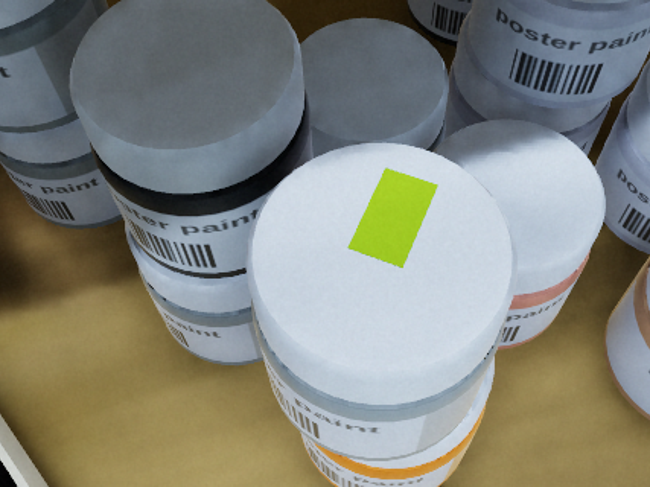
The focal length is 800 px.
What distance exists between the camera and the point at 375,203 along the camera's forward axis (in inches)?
5.49

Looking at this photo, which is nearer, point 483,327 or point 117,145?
point 483,327

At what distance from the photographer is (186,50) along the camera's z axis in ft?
0.518

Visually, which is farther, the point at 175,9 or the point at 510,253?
the point at 175,9

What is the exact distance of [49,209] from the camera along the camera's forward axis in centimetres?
24.9

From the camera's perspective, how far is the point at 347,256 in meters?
0.135

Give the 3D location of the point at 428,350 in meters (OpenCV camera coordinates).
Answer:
(0.016, 0.017, 0.126)

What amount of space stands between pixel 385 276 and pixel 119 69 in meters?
0.068

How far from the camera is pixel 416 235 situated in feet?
0.446

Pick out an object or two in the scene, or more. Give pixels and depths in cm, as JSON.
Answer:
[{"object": "paint jar", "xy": [629, 343], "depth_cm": 21.2}]

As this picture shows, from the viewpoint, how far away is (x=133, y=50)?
158 mm

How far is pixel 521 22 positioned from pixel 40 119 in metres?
0.124

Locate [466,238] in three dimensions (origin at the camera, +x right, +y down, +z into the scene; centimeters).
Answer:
(2.4, -0.1, 13.6)

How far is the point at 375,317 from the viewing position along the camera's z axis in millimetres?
129

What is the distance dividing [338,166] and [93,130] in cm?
4.8

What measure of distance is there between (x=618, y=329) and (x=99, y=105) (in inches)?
5.88

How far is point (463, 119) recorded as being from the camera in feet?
0.779
